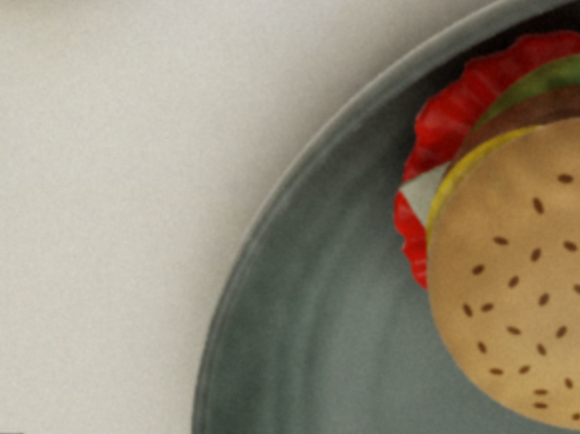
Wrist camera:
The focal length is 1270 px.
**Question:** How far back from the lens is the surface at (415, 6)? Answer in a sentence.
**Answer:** The depth of the surface at (415, 6) is 28.1 cm.

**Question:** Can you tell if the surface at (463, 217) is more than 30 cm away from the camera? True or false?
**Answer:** false

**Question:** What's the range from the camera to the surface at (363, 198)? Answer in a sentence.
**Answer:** From where the picture was taken, the surface at (363, 198) is about 29.3 cm away.

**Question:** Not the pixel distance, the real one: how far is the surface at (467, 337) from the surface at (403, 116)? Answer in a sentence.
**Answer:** Between the surface at (467, 337) and the surface at (403, 116), the distance is 6.2 cm.

